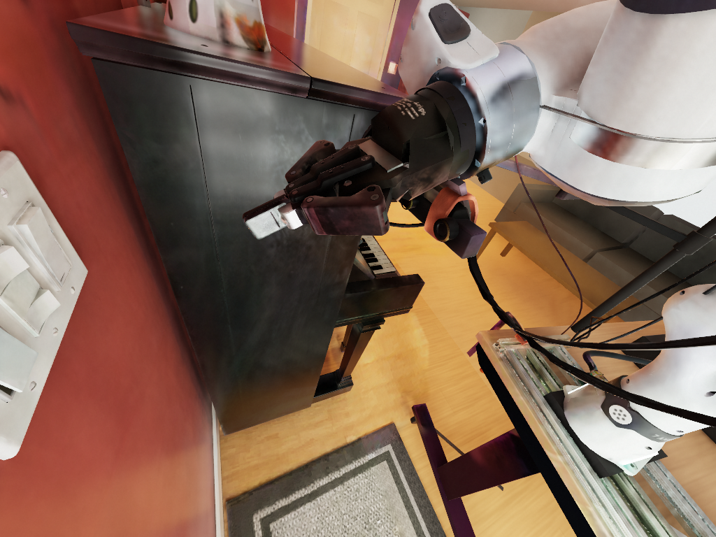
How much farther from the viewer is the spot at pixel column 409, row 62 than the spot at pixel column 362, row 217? 2.1 inches
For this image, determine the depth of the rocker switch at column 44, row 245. 7.8 inches
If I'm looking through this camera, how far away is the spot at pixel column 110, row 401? 11.5 inches
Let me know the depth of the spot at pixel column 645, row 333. 41.3 inches
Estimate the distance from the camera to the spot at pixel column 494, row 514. 43.5 inches
